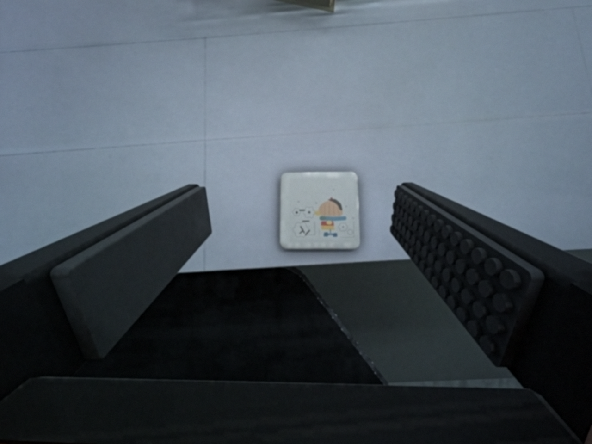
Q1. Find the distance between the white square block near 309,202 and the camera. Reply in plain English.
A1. The distance from the camera to the white square block near 309,202 is 18.4 centimetres.

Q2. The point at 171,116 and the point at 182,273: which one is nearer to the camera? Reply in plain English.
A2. Between the point at 171,116 and the point at 182,273, the lens is nearest to the point at 171,116.

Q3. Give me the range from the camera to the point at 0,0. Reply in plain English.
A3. From where the picture was taken, the point at 0,0 is about 22.5 centimetres away.

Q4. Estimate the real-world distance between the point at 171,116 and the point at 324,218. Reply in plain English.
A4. distance from the point at 171,116 to the point at 324,218 is roughly 14.7 centimetres

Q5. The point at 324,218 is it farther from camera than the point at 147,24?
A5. nope

